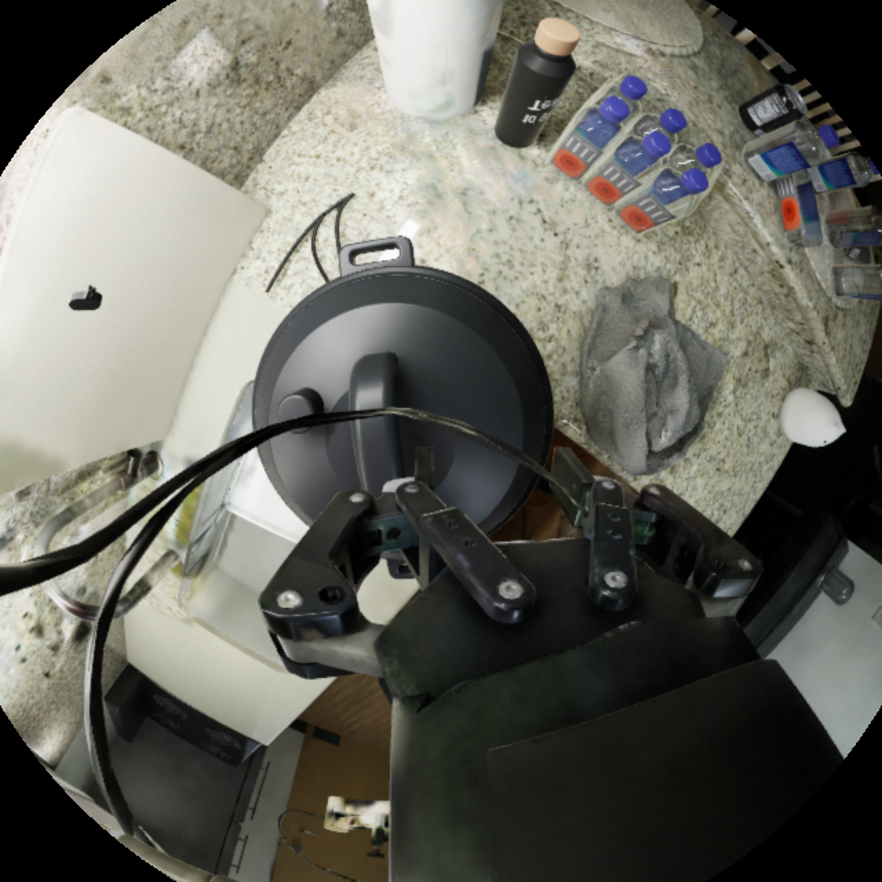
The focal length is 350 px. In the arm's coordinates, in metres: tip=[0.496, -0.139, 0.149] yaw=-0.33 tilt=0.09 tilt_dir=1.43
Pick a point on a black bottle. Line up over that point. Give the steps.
Black bottle: at (531, 105)
Where the gripper would land: (473, 417)
Offset right in the picture ≈ 0.081 m
Offset up in the picture ≈ 0.361 m
Picture right, in the arm's axes = (cos(yaw), sin(yaw)) = (cos(-0.33), sin(-0.33)) = (0.946, -0.324)
Picture up, in the arm's axes = (-sin(yaw), cos(yaw)) = (0.324, 0.946)
Move = offset right · picture right + offset up · picture up = 0.081 · (0.946, -0.324) + 0.361 · (0.324, 0.946) = (0.194, 0.315) m
Target = tip + move = (0.496, -0.139) + (0.194, 0.315) = (0.690, 0.176) m
Length of the move = √(0.194² + 0.315²) = 0.370 m
Lined up before the move (within 0.02 m)? 0.370 ≥ 0.02, so no
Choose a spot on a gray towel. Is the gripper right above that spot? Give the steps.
Gray towel: at (670, 382)
Where the gripper would land: (473, 417)
Offset right in the picture ≈ 0.308 m
Offset up in the picture ≈ 0.018 m
Picture right, in the arm's axes = (cos(yaw), sin(yaw)) = (cos(-0.33), sin(-0.33)) = (0.946, -0.324)
Picture up, in the arm's axes = (-sin(yaw), cos(yaw)) = (0.324, 0.946)
Move = offset right · picture right + offset up · picture up = 0.308 · (0.946, -0.324) + 0.018 · (0.324, 0.946) = (0.297, -0.083) m
Target = tip + move = (0.496, -0.139) + (0.297, -0.083) = (0.793, -0.222) m
Length of the move = √(0.297² + (-0.083)²) = 0.308 m
Lined up (within 0.02 m)? 0.308 ≥ 0.02, so no
